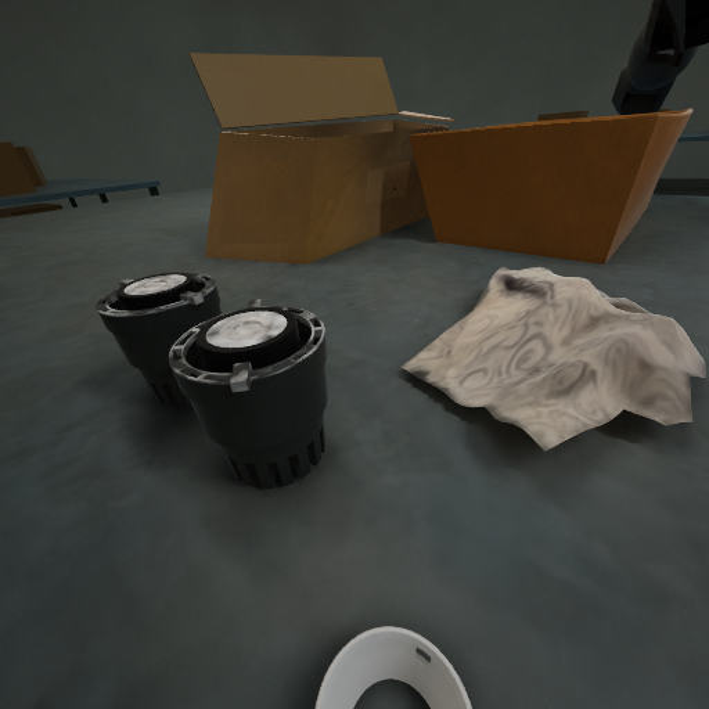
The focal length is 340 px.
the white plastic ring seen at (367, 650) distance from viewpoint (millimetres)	97
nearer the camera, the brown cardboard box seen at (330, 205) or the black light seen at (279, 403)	black light
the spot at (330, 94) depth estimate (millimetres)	558
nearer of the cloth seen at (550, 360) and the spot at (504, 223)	cloth seen at (550, 360)
